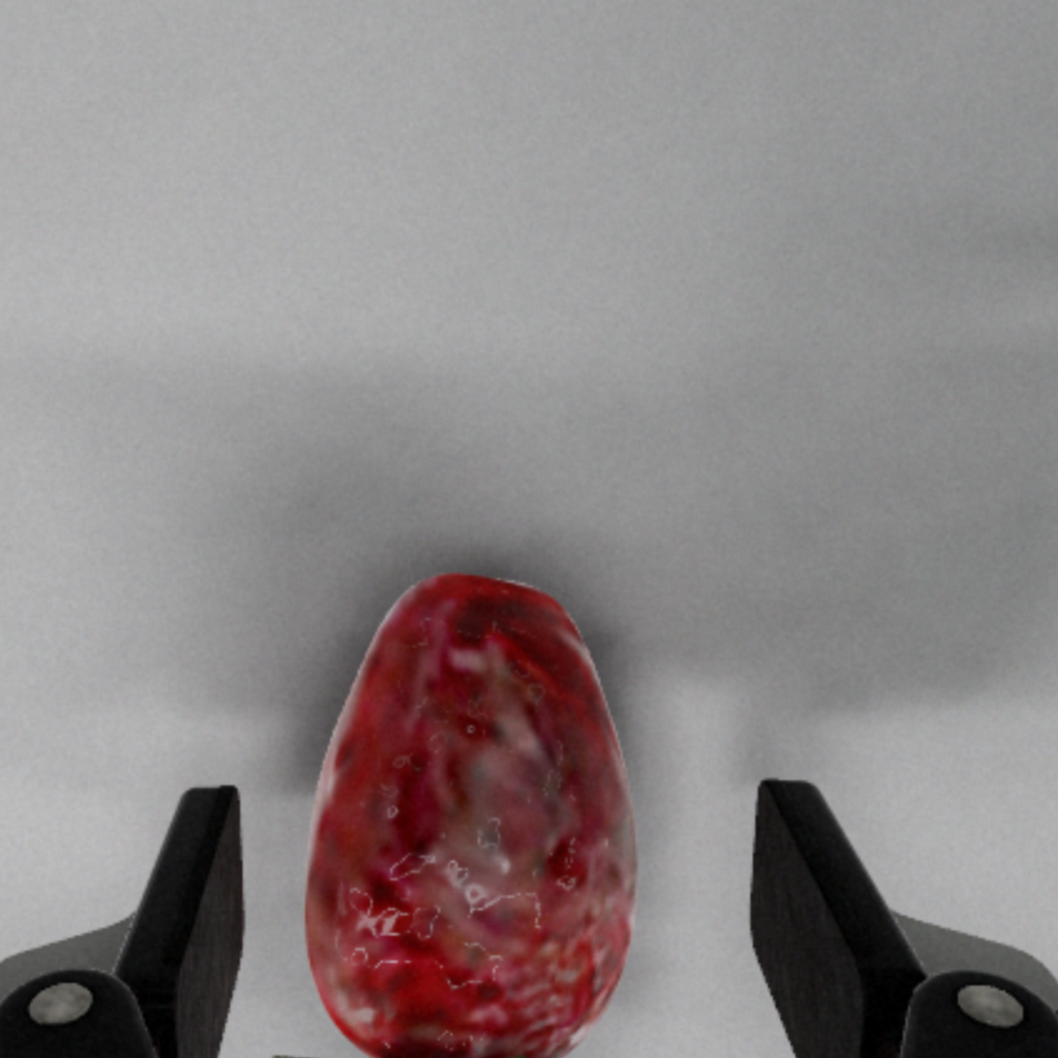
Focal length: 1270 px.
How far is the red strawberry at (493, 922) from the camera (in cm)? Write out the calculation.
Physical size ≈ 3.9 cm
Opposite edges: (305, 893), (629, 944)
Size in the image = √((629 - 305)² + (944 - 893)²) = 328 px
Distance = focal length × physical size / size in the image = 1270 × 3.9 / 328 = 15.1 cm
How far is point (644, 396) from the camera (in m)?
0.157
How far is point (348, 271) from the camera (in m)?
0.153
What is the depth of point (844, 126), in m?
0.149
